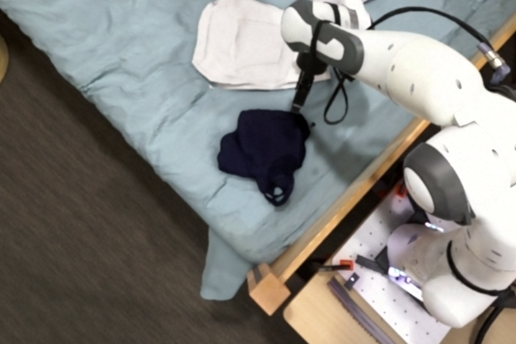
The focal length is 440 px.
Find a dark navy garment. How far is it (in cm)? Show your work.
Location: (267, 155)
Opposite edges: (236, 126), (300, 168)
Span in the image = √((300 - 236)² + (168 - 126)²) = 77 px
Real span ≈ 19.8 cm
Depth = focal length × real span / span in the image = 440 × 19.8 / 77 = 113.1 cm
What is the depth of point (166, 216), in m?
1.848
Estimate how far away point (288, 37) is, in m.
0.820
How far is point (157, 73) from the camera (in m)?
1.167
